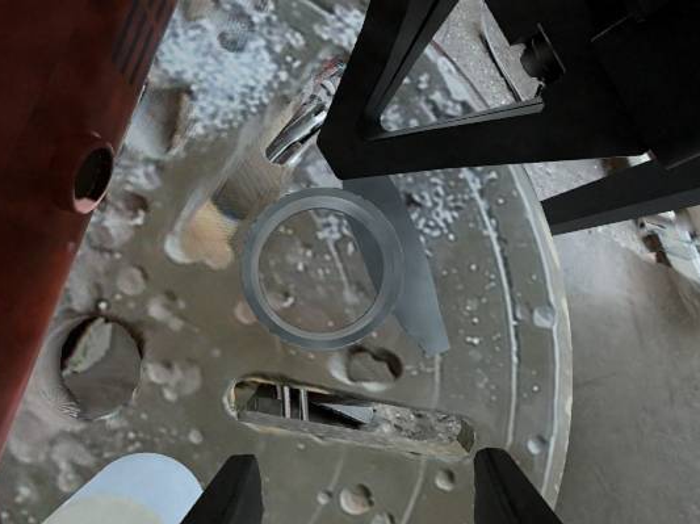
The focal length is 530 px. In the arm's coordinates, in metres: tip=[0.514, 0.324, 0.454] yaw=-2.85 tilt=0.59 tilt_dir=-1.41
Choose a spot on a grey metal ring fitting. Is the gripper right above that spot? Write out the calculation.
Grey metal ring fitting: pixel (401, 275)
Where the gripper would land: (320, 317)
Error right in the image ≈ 0.012 m
Error up in the image ≈ 0.037 m
Image right, in the arm's axes = (cos(yaw), sin(yaw)) = (cos(-2.85), sin(-2.85)) = (-0.958, -0.287)
Image up, in the arm's axes = (-sin(yaw), cos(yaw)) = (0.287, -0.958)
Move = error right × image right + error up × image up = 0.012 × (-0.958, -0.287) + 0.037 × (0.287, -0.958) = (-0.001, -0.039) m
Target = tip + move = (0.514, 0.324) + (-0.001, -0.039) = (0.513, 0.285) m
Length of the move = √((-0.001)² + (-0.039)²) = 0.039 m
Lined up (within 0.02 m)? 0.039 ≥ 0.02, so no
